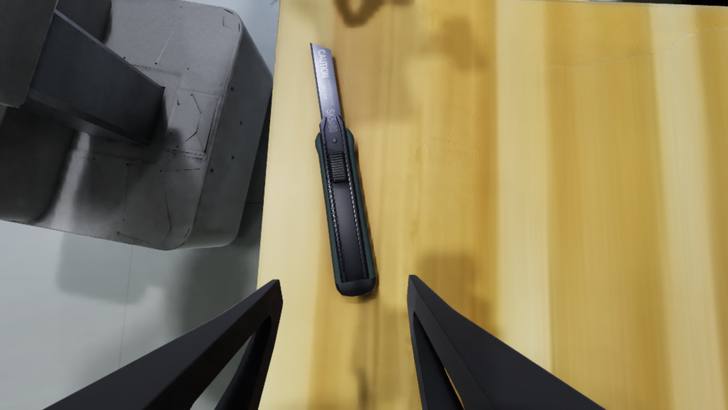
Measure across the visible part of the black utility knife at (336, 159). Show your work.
Real size ≈ 22.4 cm
Edges: (318, 45), (358, 296)
Size in pixels = √((358 - 318)² + (296 - 45)²) = 254 px
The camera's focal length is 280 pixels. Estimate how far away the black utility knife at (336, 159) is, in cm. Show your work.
Depth = focal length · real size / size in pixels = 280 · 22.4 / 254 = 24.7 cm
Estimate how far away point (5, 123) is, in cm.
43.8
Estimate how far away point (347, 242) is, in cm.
23.4
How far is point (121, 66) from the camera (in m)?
0.454
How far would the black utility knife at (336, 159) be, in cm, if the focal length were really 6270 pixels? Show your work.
Depth = focal length · real size / size in pixels = 6270 · 22.4 / 254 = 552.9 cm
